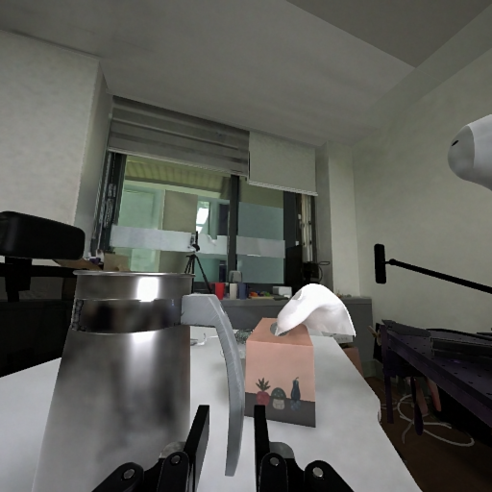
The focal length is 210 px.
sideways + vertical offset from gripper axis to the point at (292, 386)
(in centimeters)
Right: 8.6 cm / down: 9.4 cm
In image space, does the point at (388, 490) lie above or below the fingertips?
Below
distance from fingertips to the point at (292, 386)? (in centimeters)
Approx. 25.0 cm
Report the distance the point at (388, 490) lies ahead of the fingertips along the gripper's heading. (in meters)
Approx. 0.109 m
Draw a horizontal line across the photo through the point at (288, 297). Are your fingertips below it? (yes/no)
Yes
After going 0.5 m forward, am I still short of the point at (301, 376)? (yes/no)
No
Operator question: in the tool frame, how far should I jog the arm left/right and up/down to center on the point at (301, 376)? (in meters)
Right: 0.100 m / down: 0.077 m
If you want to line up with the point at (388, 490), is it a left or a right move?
Right
